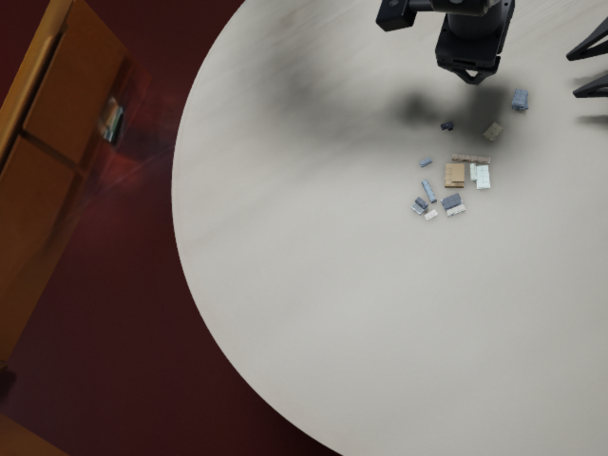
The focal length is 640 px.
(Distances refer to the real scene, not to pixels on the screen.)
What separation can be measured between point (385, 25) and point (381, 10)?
17mm

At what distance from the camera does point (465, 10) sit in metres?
0.601

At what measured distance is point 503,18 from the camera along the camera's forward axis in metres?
0.693

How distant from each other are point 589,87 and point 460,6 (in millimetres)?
252

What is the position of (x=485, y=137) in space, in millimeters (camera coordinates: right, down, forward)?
(239, -119, 842)

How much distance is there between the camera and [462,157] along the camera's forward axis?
33.08 inches

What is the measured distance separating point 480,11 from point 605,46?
0.278 metres

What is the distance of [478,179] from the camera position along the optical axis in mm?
826

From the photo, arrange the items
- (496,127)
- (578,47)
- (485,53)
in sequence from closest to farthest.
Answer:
(485,53) → (578,47) → (496,127)

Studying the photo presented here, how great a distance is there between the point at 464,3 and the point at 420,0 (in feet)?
0.404

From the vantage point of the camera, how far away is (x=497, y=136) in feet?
2.755

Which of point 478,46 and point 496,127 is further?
point 496,127

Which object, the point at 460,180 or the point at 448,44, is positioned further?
the point at 460,180

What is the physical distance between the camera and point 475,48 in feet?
2.268

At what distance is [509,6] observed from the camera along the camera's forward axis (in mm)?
697

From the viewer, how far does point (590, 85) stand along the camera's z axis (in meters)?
0.755

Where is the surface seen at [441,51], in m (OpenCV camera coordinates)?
(0.151, -0.193, 0.702)

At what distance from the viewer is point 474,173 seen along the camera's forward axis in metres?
0.827

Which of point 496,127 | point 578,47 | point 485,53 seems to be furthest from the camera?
point 496,127

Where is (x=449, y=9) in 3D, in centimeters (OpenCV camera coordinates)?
(13.8, -20.7, 60.8)

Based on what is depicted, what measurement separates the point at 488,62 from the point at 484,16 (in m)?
0.049

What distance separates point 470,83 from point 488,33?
10.2 cm

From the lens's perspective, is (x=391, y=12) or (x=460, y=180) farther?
(x=460, y=180)
